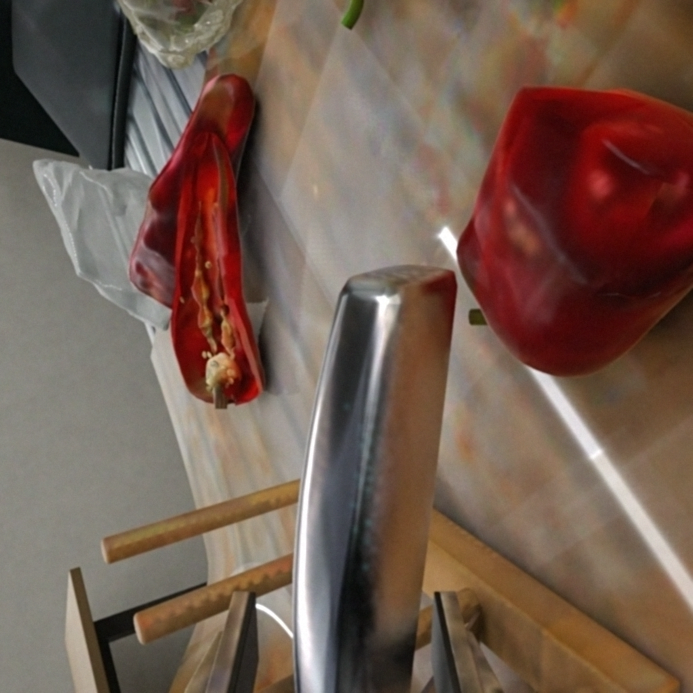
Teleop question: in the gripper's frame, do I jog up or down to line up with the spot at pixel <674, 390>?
Up.

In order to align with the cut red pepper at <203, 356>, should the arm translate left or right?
Left.

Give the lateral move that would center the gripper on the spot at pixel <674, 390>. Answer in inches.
3.0 in to the right.

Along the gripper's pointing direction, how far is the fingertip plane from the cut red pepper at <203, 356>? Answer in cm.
Approx. 22.1 cm.

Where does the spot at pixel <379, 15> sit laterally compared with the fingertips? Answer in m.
0.012 m to the right.

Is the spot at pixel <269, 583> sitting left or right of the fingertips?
Left.

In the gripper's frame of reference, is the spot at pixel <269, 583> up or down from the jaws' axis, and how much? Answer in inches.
1.0 in down.

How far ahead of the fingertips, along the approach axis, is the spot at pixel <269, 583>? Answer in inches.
Approx. 2.0 in.

